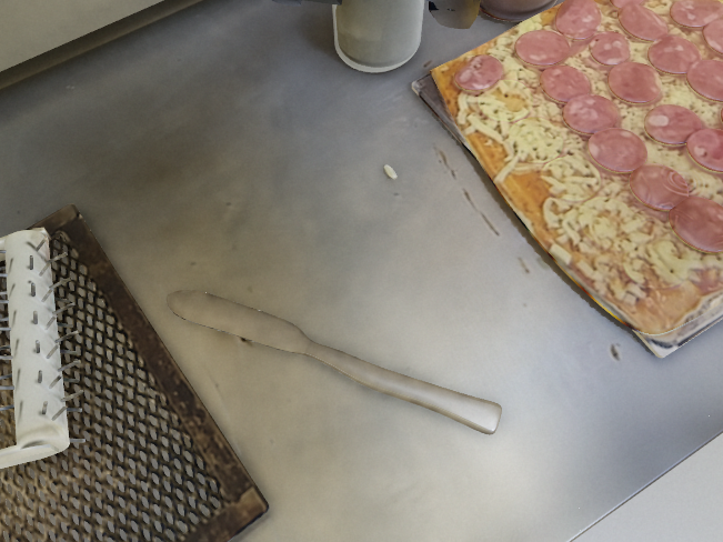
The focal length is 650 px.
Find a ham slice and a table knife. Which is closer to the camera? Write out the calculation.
Ham slice: at (590, 120), depth ≈ 43.2 cm
Table knife: at (244, 328), depth ≈ 39.0 cm
Depths: 39.0 < 43.2
Closer to the camera: table knife
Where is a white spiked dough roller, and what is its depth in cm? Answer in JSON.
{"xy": [38, 295], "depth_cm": 37.3}
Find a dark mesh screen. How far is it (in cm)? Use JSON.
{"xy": [127, 312], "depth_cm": 40.0}
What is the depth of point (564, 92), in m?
0.446
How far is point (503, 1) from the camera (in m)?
0.491
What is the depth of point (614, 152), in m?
0.417
